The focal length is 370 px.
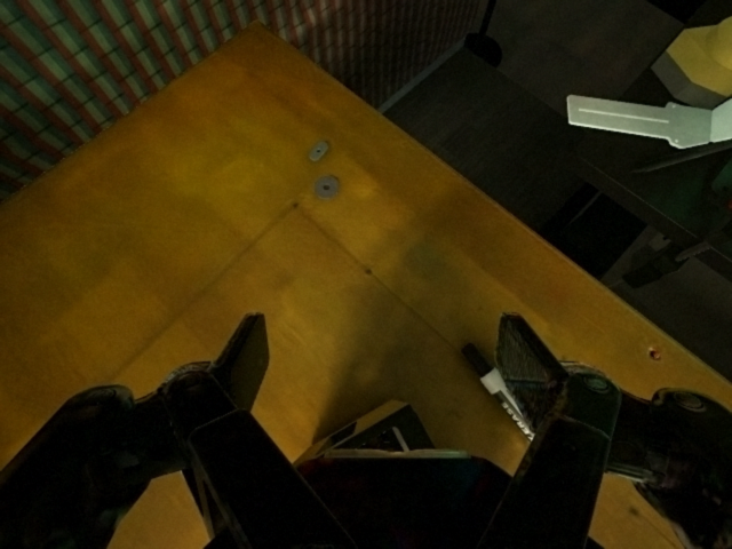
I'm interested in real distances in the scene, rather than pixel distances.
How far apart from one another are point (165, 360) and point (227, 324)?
0.196 ft

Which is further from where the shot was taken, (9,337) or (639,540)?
(9,337)

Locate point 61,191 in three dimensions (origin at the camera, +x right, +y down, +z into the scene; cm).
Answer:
(-30.9, -8.4, 37.5)

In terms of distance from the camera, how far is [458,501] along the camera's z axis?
65 millimetres

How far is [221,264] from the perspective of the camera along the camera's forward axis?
35.1 cm

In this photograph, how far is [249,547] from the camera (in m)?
0.051

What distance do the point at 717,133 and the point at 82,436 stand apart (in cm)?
60.7

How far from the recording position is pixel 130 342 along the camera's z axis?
12.94 inches

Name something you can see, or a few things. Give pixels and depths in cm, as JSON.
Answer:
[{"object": "white bracket", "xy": [685, 124], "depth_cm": 43.7}]

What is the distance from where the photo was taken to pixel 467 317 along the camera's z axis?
33.6cm

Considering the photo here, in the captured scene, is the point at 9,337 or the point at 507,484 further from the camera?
the point at 9,337

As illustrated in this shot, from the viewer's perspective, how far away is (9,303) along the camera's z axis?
339mm

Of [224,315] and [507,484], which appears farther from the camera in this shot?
[224,315]

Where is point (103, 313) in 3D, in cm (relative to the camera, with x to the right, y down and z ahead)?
(-23.9, 3.6, 33.6)

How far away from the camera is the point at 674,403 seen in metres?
0.084

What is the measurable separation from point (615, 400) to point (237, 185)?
0.368 metres

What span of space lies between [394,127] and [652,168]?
295mm

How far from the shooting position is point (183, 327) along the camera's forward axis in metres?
0.333
